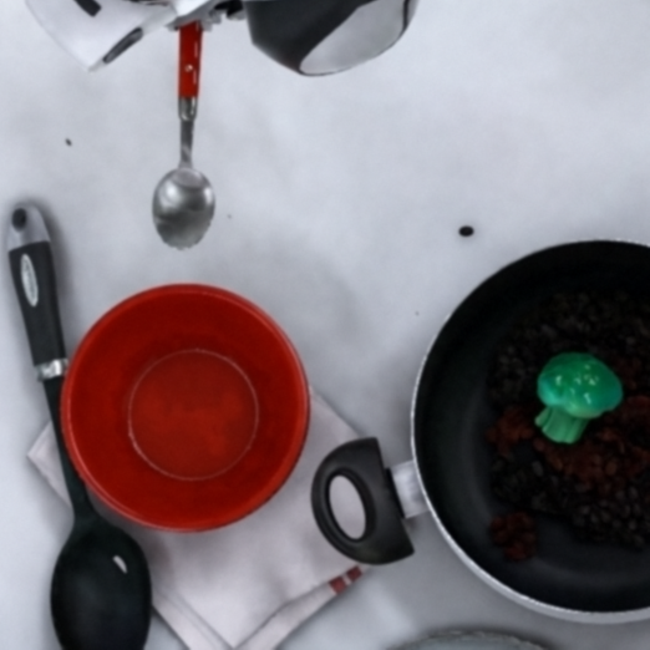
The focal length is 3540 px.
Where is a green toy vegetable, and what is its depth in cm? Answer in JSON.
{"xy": [594, 386], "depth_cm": 230.8}
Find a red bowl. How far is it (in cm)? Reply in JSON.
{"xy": [167, 442], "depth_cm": 236.6}
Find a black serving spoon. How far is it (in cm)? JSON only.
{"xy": [101, 592], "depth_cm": 237.0}
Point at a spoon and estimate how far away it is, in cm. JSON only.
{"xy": [187, 226], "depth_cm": 233.2}
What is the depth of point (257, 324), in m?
2.328
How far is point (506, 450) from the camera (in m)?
2.354
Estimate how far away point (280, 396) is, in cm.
234.5
